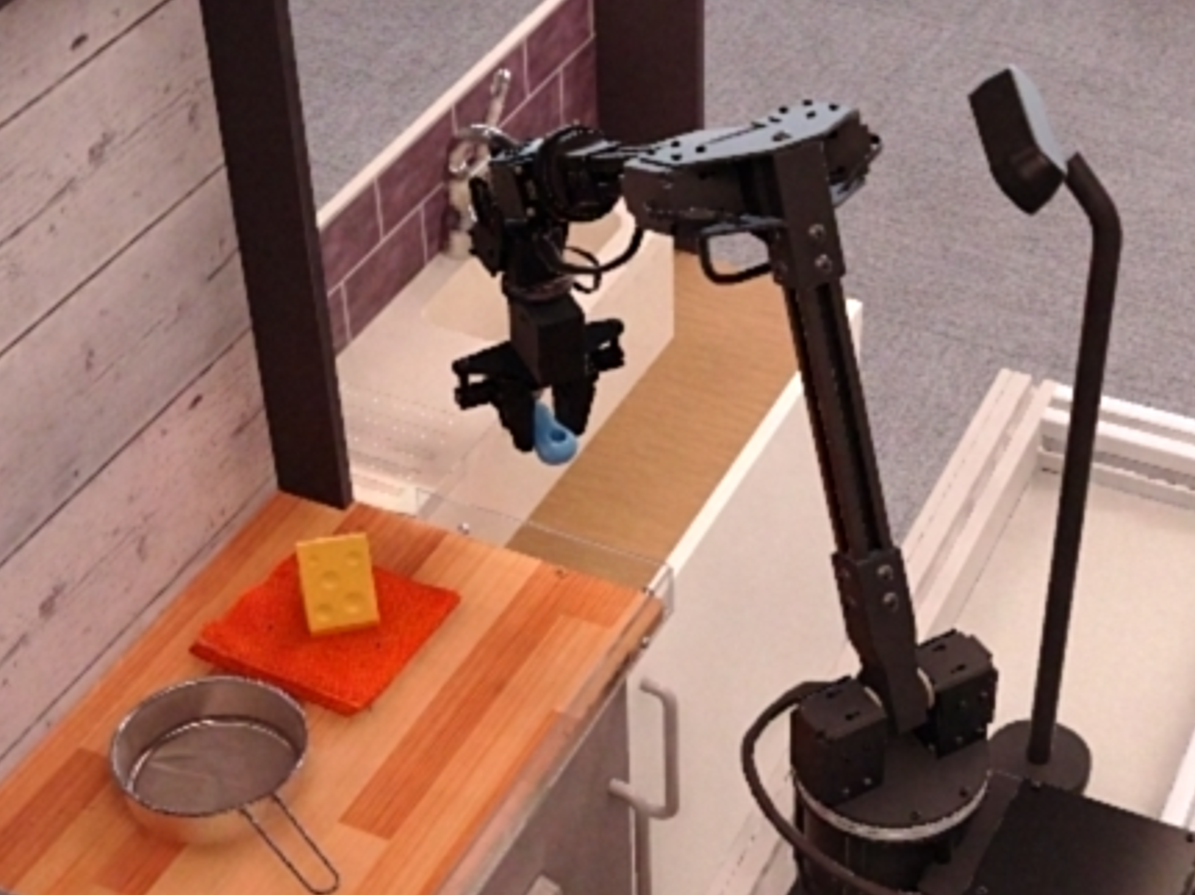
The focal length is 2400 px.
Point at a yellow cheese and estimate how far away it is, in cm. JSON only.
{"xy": [347, 602], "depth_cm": 132.2}
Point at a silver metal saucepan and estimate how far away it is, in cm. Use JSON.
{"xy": [234, 735], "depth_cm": 127.6}
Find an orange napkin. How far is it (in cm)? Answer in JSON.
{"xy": [273, 624], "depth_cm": 133.0}
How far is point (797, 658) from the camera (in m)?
1.905
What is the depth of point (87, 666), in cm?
129.0
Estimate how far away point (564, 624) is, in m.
1.351
